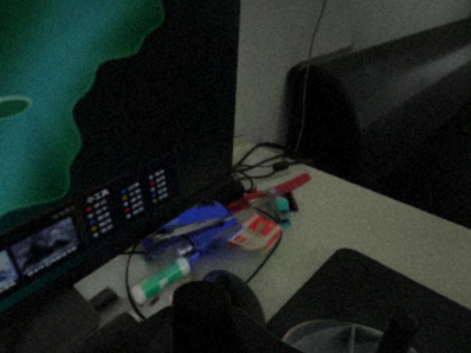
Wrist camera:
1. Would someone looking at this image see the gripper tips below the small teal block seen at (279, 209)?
yep
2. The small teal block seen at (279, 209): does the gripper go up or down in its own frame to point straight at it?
down
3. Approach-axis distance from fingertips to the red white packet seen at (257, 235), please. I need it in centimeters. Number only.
35.6
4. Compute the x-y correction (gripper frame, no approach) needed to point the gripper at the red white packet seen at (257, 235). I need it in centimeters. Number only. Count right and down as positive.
6.1, 10.6
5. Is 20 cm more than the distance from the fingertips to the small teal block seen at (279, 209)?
nope
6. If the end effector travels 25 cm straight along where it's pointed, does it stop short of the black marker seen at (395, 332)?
nope
